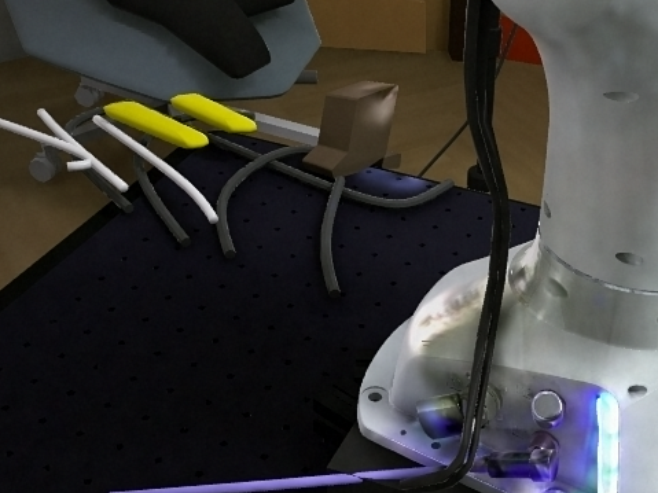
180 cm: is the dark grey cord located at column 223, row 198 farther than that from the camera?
no

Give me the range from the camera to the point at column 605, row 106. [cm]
roughly 49.7 cm

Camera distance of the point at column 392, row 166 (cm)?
roughly 106.2 cm

